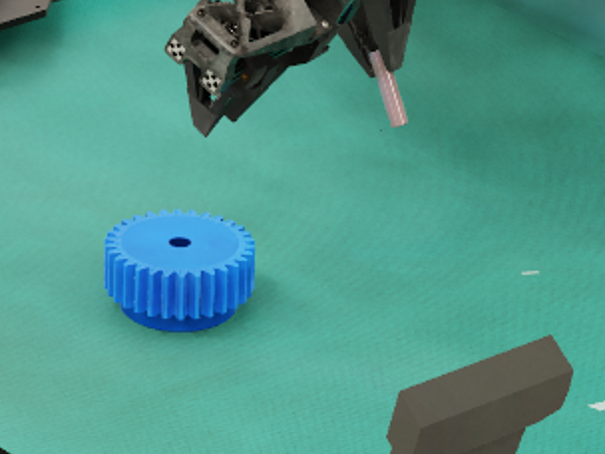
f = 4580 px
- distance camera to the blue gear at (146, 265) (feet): 10
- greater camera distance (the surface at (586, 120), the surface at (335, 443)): surface at (586, 120)
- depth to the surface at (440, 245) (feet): 10
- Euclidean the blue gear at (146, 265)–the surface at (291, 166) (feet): 1
